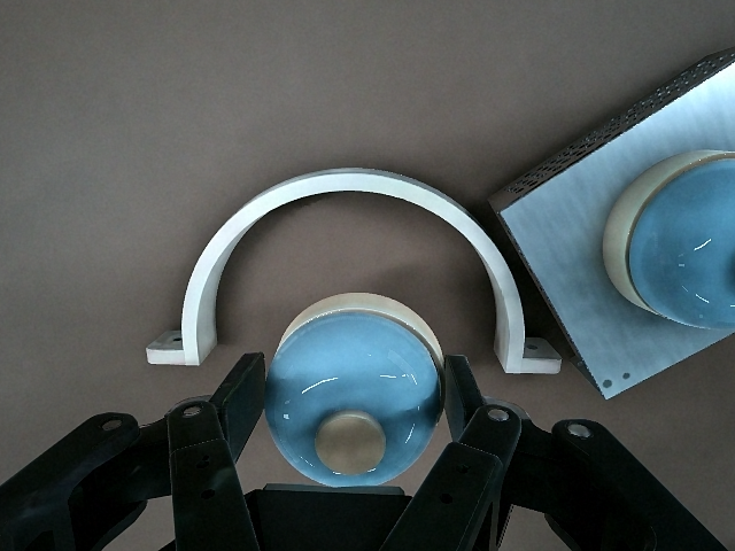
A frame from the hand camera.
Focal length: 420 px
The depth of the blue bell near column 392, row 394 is 12.4 centimeters.
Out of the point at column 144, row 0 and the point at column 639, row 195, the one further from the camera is the point at column 144, row 0.
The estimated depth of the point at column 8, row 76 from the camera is 19.3 centimeters.
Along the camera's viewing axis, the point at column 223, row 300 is 22.0 centimeters out.
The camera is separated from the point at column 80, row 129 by 19.8 centimeters.
